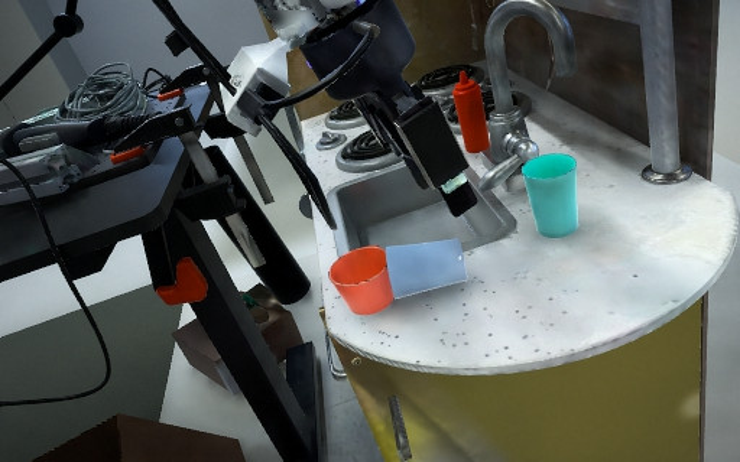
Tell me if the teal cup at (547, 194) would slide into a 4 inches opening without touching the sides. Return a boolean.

true

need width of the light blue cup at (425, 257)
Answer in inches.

Roughly 1.6 inches.

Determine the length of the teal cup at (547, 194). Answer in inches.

Probably 3.1 inches.

